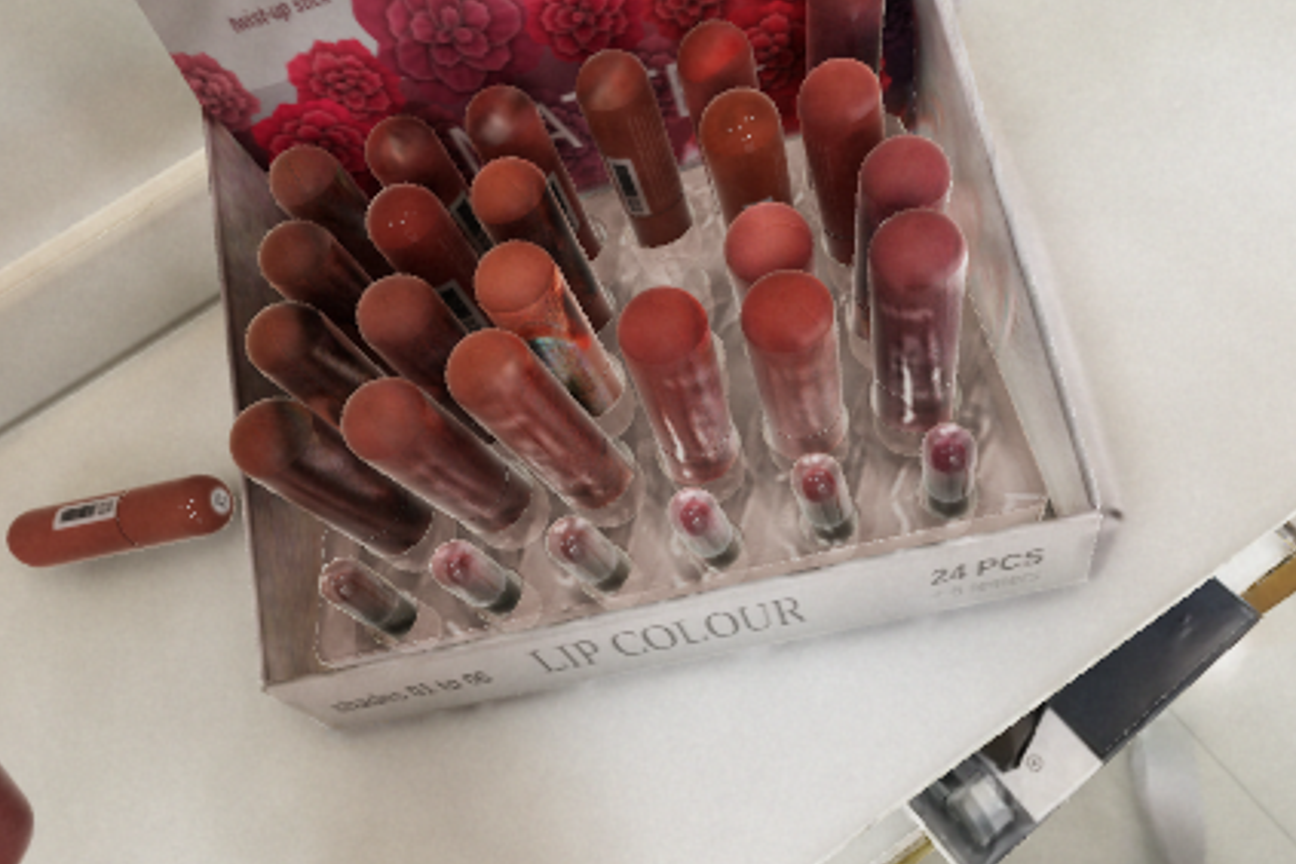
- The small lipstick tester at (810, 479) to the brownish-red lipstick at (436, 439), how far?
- around 9 cm
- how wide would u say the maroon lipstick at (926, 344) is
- around 2 cm
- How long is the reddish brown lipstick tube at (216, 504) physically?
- around 8 cm
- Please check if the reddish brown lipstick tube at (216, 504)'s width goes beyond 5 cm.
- nope
